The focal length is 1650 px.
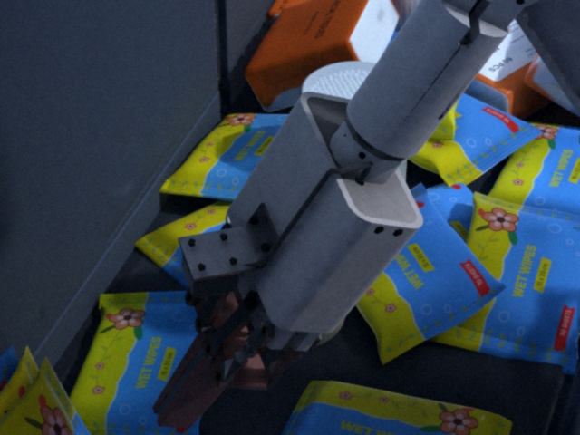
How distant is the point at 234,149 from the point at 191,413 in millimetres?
328

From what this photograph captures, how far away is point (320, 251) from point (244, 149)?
417 mm

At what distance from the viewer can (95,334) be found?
3.395ft

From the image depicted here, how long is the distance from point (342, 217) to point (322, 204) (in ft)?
0.057

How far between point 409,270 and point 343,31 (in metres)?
0.225

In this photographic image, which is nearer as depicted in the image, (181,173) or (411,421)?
(411,421)

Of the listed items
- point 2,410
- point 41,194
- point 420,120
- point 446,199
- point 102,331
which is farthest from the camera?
point 446,199

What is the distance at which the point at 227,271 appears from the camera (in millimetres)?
794

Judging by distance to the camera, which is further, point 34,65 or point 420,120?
point 34,65

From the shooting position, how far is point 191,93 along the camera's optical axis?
1173mm

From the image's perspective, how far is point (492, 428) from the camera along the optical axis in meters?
0.970

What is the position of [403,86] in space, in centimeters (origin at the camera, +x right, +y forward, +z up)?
(5.1, 73.5, 5.8)

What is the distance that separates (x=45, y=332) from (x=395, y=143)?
0.337 m

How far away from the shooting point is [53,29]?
0.933m

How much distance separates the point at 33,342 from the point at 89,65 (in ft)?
0.555

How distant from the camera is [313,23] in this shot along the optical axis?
1236 millimetres

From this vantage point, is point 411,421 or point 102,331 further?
point 102,331

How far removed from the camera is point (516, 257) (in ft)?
3.512

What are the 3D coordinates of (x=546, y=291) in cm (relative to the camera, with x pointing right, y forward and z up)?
(16.3, 105.0, -4.7)

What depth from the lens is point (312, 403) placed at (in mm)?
980

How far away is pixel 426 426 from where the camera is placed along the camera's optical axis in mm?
960

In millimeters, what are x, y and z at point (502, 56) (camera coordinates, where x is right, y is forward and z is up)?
(160, 1243, 121)

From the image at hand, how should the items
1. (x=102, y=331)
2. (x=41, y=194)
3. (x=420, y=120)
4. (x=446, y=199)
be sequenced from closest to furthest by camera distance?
(x=420, y=120) < (x=41, y=194) < (x=102, y=331) < (x=446, y=199)
